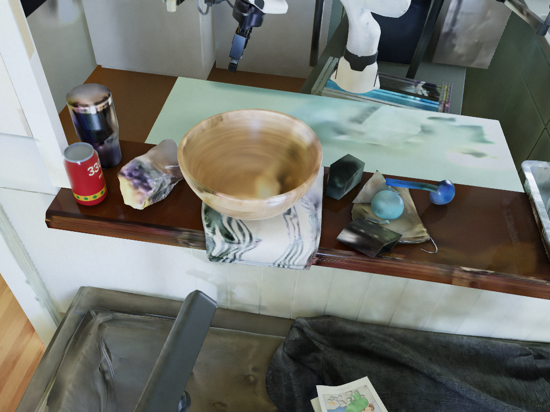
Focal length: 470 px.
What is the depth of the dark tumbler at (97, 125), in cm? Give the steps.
Actual span ≈ 18.7 cm
Edges: (84, 83), (110, 167)
Span in the image = √((110 − 84)² + (167 − 83)²) = 88 px
Depth = focal length × actual span ÷ span in the image = 470 × 18.7 ÷ 88 = 99.9 cm
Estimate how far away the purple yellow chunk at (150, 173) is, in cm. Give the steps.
Actual span ≈ 10.0 cm
Edges: (139, 156), (165, 197)
Span in the image = √((165 − 139)² + (197 − 156)²) = 49 px
Depth = focal length × actual span ÷ span in the image = 470 × 10.0 ÷ 49 = 95.9 cm
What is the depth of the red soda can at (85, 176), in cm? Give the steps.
Actual span ≈ 12.8 cm
Edges: (75, 143), (95, 204)
Span in the image = √((95 − 75)² + (204 − 143)²) = 64 px
Depth = focal length × actual span ÷ span in the image = 470 × 12.8 ÷ 64 = 94.0 cm
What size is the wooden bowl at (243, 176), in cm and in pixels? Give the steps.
Actual span ≈ 27.1 cm
Edges: (178, 164), (321, 164)
Span in the image = 321 − 178 = 143 px
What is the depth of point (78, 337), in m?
1.148
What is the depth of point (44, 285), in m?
1.297
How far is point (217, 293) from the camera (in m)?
1.209
